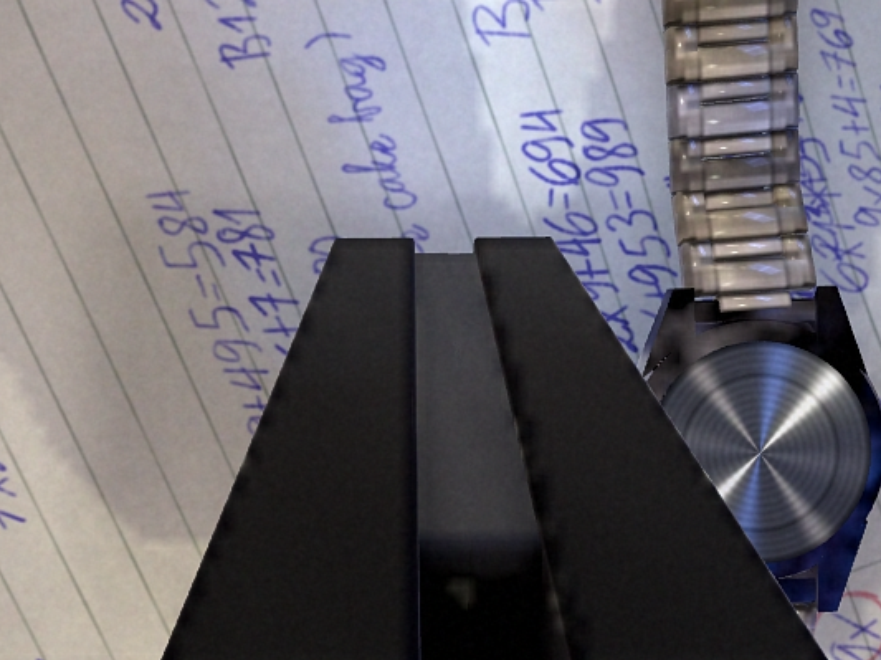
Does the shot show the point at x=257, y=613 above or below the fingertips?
Below.
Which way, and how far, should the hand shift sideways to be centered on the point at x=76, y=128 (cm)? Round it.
4 cm left.
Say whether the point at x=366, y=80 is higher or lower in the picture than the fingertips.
Higher.
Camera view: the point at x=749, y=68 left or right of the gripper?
Right.
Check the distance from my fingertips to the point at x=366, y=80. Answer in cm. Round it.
Approx. 4 cm.
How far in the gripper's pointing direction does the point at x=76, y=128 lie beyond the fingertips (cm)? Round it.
Approx. 2 cm.
